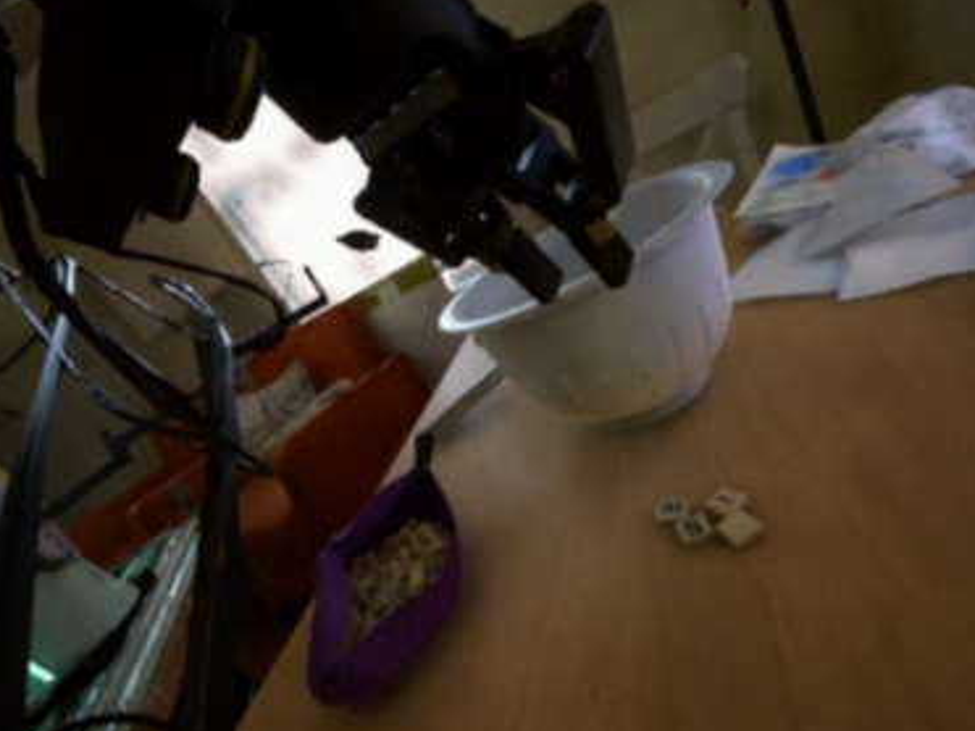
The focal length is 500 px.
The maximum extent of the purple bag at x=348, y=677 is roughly 17.7 cm.
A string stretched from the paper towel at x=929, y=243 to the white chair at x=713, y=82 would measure 87.2 cm.
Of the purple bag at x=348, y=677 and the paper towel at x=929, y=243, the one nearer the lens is the purple bag.
